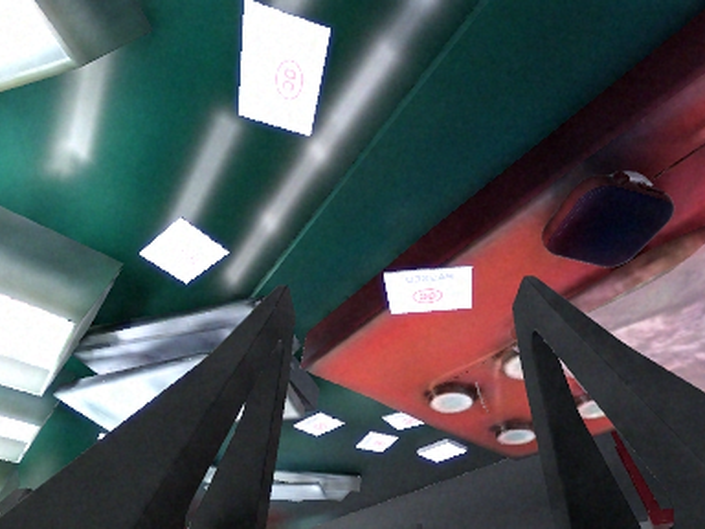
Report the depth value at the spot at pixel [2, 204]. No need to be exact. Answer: around 0.23m
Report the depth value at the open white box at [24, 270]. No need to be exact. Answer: around 0.22m
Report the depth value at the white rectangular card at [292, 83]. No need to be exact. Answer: around 0.17m
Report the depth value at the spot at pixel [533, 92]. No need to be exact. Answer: around 0.16m
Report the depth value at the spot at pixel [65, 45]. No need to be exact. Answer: around 0.12m
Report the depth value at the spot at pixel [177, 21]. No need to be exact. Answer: around 0.16m
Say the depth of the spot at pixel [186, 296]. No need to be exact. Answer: around 0.27m
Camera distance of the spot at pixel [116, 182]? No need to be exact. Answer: around 0.21m
